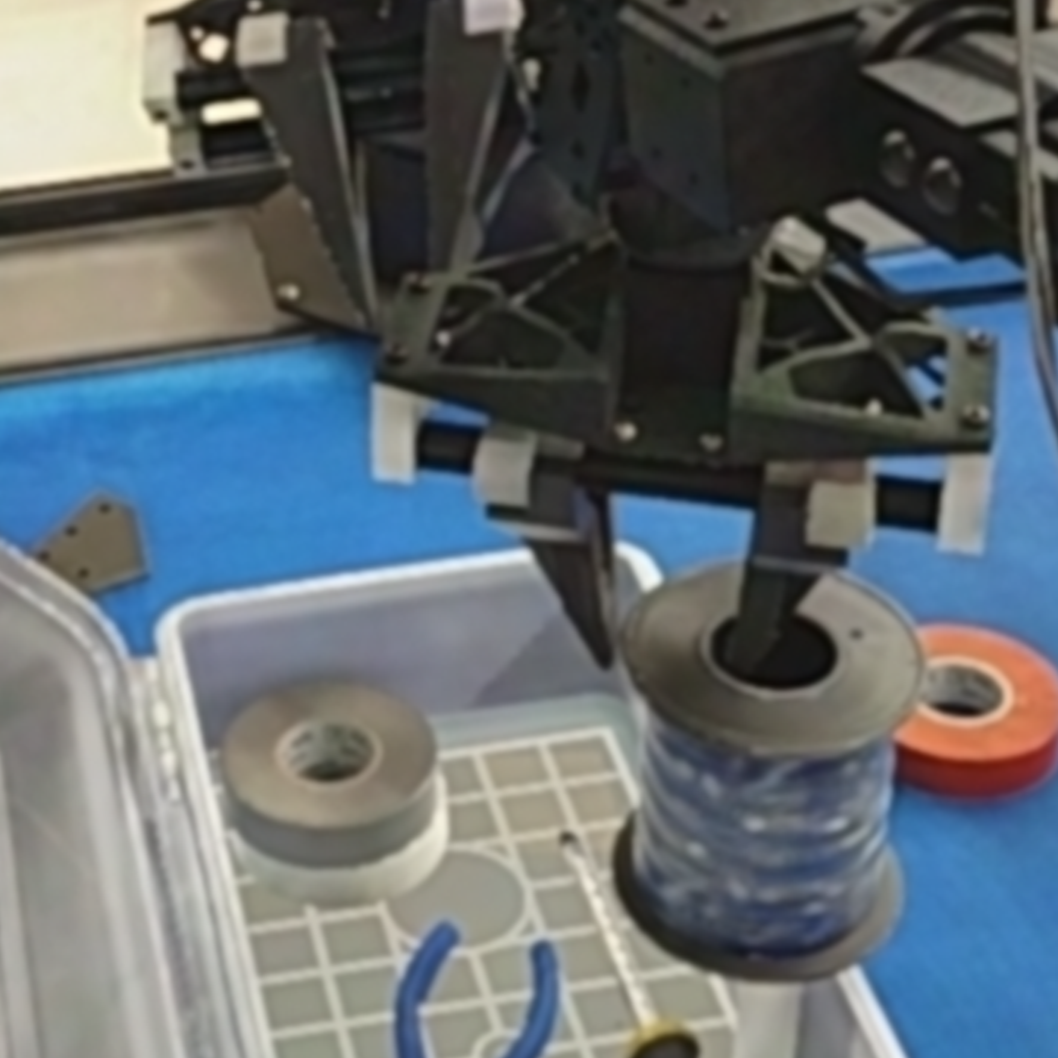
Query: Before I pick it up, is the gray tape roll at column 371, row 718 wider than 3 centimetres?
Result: yes
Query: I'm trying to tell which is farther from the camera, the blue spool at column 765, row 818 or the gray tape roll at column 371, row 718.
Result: the gray tape roll
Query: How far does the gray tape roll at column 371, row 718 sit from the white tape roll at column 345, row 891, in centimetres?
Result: roughly 6.2 centimetres
